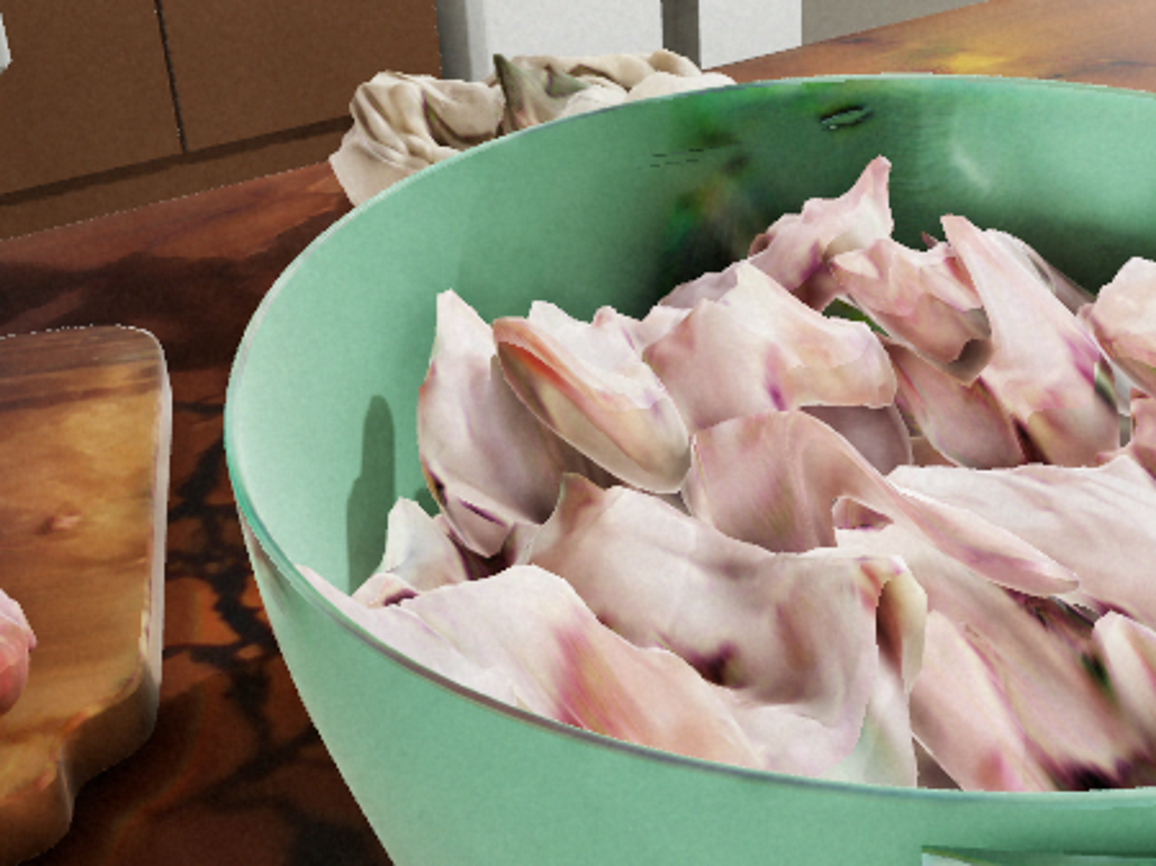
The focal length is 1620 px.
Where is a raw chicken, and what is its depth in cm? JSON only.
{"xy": [571, 402], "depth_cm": 35.4}
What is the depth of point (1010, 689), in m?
0.321
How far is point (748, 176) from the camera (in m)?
0.462
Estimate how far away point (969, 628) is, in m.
0.328
